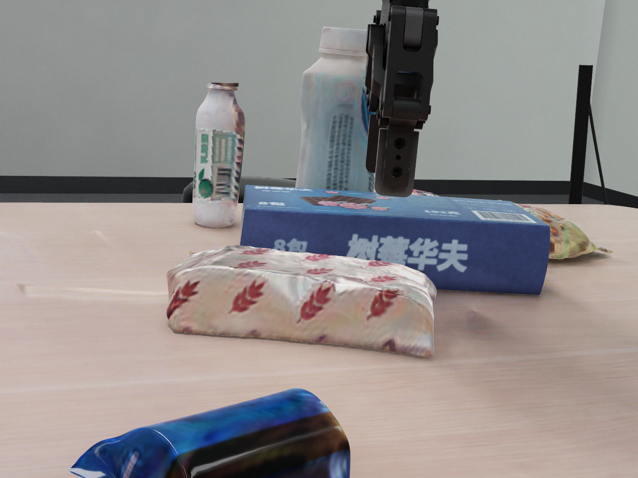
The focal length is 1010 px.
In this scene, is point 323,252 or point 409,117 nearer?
point 409,117

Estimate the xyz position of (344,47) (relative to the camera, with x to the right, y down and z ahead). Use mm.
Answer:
(20, -151, 791)

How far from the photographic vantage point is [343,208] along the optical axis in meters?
0.70

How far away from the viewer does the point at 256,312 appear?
22.24 inches

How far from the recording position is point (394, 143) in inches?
22.00

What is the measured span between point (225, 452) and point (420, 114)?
0.858 ft

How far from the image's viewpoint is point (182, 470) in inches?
12.51

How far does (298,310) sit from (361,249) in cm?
13.4

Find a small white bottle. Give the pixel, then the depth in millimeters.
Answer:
[212, 179], 834 millimeters

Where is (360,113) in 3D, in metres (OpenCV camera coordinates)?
(0.032, -0.099, 0.793)

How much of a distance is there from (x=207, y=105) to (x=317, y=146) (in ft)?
0.33

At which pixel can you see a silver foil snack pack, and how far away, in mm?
(345, 285), 563 mm

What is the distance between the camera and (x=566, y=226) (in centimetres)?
80.6

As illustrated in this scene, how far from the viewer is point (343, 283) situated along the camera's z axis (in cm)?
56.4

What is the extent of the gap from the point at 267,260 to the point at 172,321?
0.07m

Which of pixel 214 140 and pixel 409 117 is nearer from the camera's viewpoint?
pixel 409 117

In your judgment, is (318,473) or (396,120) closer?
(318,473)

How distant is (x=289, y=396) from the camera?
367mm

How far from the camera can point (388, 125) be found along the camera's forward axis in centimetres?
55.9
